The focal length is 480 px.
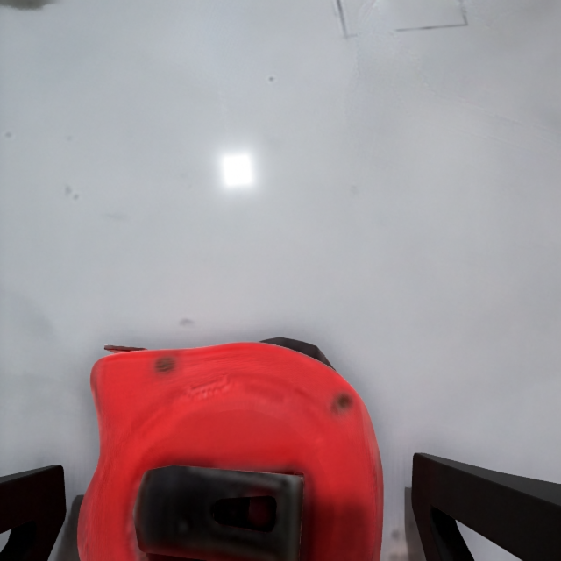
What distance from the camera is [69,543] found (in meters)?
0.132

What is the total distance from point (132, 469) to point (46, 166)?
0.106m

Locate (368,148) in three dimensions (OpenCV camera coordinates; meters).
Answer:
(0.030, -0.045, 0.163)

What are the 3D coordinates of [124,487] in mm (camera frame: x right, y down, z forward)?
(-34, 45, 104)

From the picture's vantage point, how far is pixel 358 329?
148 mm

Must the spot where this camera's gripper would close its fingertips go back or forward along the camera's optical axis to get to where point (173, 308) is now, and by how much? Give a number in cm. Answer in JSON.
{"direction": "forward", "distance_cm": 2.6}

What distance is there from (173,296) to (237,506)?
68mm

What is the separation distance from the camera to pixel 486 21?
0.580ft

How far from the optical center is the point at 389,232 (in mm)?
156

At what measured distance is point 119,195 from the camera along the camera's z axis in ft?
0.517

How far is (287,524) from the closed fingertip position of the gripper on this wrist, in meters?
0.029

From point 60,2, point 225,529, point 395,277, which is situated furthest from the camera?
point 60,2

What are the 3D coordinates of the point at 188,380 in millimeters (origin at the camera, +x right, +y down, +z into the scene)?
(-21, 23, 112)

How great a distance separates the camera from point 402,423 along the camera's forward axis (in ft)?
0.465

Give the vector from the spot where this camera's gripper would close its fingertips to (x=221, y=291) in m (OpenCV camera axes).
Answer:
(-0.008, -0.048, 0.027)

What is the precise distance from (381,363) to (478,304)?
0.036m

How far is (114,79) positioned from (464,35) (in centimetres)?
12.6

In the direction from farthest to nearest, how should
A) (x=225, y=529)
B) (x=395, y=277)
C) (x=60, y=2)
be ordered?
(x=60, y=2), (x=395, y=277), (x=225, y=529)

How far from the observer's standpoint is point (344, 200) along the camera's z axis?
159mm

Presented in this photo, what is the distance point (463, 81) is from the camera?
0.171 m

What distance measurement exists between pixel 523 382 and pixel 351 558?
0.257 feet

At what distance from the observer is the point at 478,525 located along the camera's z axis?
8.5 cm

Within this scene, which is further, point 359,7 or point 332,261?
point 359,7

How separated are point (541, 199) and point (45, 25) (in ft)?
0.600

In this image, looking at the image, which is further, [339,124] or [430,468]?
[339,124]

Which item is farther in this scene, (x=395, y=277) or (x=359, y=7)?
(x=359, y=7)

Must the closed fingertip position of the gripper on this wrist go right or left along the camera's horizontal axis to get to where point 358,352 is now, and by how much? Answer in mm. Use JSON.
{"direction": "right", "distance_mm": 34}
